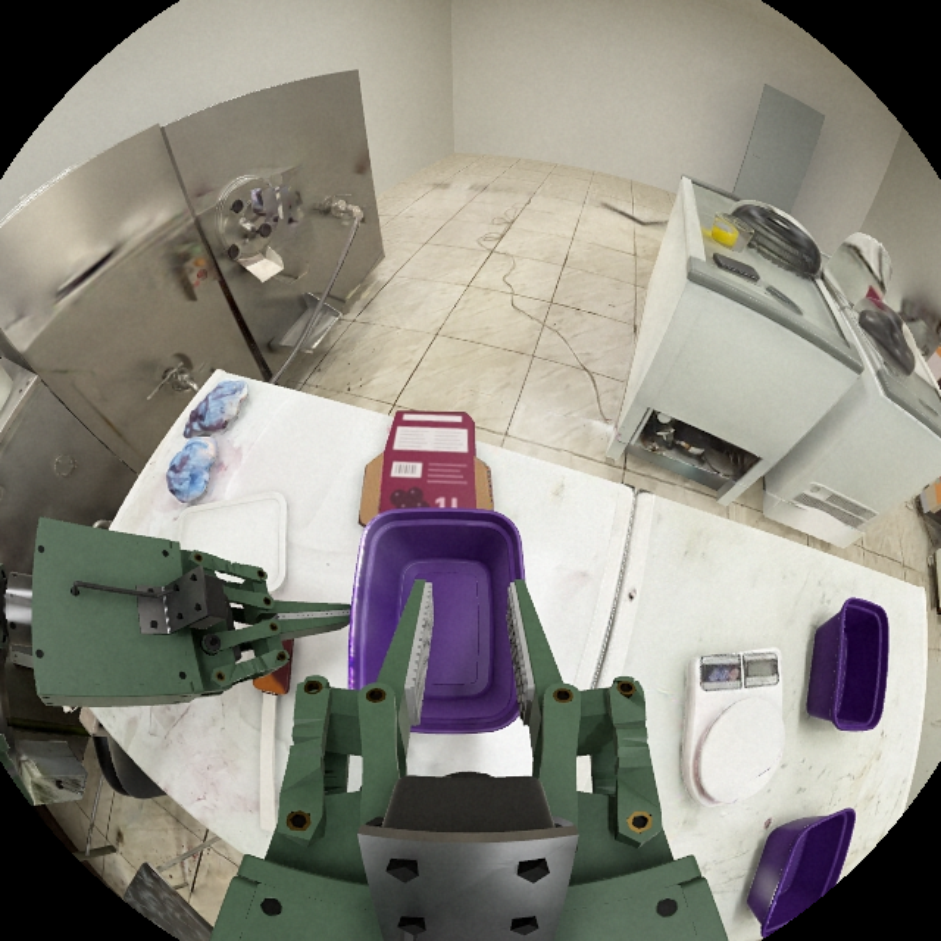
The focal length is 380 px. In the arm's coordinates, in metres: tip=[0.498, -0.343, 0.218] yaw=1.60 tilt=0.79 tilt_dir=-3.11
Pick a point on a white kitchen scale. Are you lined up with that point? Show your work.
White kitchen scale: at (740, 738)
Going straight down, the gripper lands at: (470, 635)
Offset right in the image ≈ 0.277 m
Offset up in the image ≈ -0.144 m
Image right, in the arm's axes = (cos(yaw), sin(yaw)) = (cos(1.60), sin(1.60)) = (-0.029, 1.000)
Image up, in the arm's axes = (-sin(yaw), cos(yaw)) = (-1.000, -0.029)
Move = offset right · image right + offset up · image up = 0.277 · (-0.029, 1.000) + (-0.144) · (-1.000, -0.029) = (0.136, 0.281) m
Goal = tip + move = (0.498, -0.343) + (0.136, 0.281) = (0.634, -0.062) m
Length of the move = √(0.136² + 0.281²) = 0.312 m
Lined up (within 0.02 m)? 0.312 ≥ 0.02, so no
